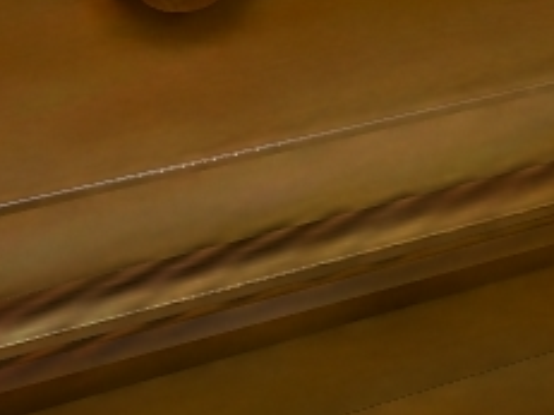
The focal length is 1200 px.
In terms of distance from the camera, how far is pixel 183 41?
0.323 m

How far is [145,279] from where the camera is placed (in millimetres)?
259

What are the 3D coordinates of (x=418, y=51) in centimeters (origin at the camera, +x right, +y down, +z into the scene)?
(3.8, -4.2, 31.7)

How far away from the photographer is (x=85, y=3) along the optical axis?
13.30 inches

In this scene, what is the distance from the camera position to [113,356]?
222 millimetres

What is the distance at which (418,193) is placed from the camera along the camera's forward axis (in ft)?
0.926

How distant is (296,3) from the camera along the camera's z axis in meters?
0.336

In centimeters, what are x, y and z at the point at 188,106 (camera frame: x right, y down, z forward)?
(-2.2, -2.5, 30.2)

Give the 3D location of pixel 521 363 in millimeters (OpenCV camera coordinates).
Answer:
(44, 28, 212)

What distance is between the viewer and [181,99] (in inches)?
11.97

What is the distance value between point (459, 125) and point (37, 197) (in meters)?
0.103

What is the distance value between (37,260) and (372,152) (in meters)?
0.083

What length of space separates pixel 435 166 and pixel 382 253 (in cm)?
3.6

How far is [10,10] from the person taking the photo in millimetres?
336

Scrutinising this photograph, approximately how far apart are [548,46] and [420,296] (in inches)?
4.39

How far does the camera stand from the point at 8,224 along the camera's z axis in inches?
10.82
